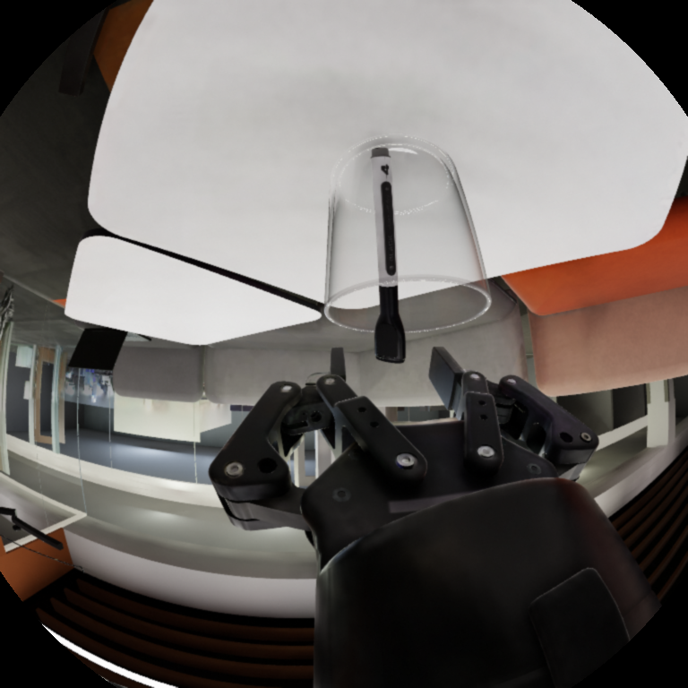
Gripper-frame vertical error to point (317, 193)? Up by 100 mm.
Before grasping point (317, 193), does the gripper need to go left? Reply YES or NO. YES.
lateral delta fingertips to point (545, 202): Right by 121 mm.
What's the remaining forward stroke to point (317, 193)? 39 mm.
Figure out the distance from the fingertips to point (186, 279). 247 mm.
